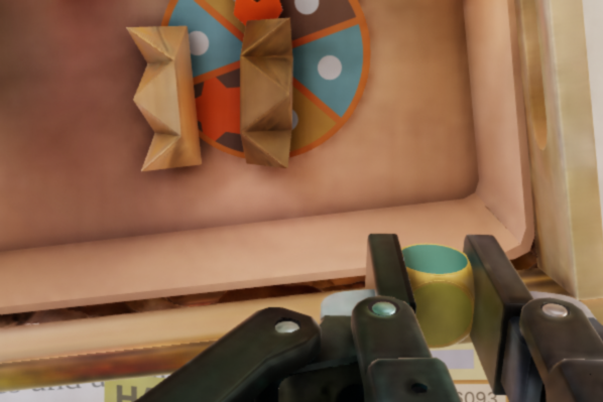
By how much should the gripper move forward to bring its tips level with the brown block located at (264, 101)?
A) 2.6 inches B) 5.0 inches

B

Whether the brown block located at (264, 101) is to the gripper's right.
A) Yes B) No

B

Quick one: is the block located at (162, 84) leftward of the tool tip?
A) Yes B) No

A

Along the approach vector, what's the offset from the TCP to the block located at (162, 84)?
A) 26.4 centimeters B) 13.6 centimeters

B

